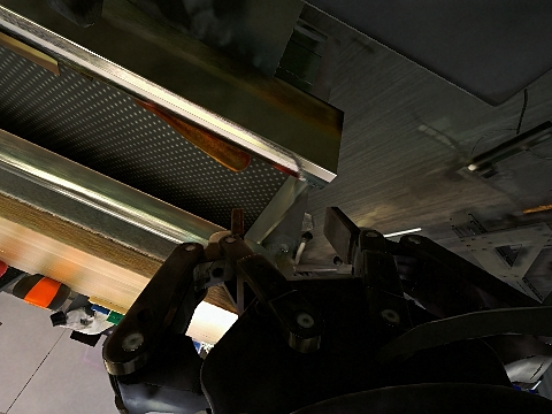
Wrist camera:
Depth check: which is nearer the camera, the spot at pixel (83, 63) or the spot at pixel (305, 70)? The spot at pixel (83, 63)
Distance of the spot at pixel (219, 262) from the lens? 10.8 centimeters
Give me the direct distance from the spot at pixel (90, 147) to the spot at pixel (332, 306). 33.4 centimeters
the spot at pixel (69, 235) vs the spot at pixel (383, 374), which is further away The spot at pixel (69, 235)
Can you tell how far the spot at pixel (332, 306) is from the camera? 8.4 centimeters
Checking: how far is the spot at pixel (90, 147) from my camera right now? 27.3 centimeters
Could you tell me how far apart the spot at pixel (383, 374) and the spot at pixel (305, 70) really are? 53.2 centimeters
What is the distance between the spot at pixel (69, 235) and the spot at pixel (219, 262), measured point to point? 17.6 centimeters
